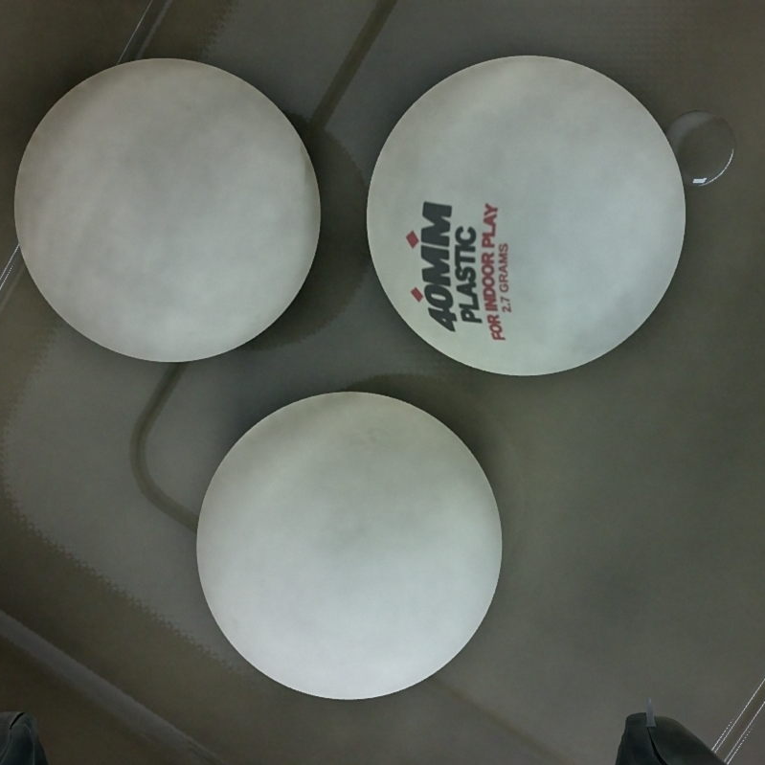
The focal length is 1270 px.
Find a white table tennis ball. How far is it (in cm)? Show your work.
Location: (365, 483)
Opposite edges: (241, 437), (457, 653)
Size in pixels = √((457 - 241)² + (653 - 437)²) = 305 px
Actual size ≈ 3.8 cm
Depth = focal length · actual size / size in pixels = 1270 · 3.8 / 305 = 15.8 cm
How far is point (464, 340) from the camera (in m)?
0.154
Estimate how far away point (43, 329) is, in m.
0.198
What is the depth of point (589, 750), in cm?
18.8
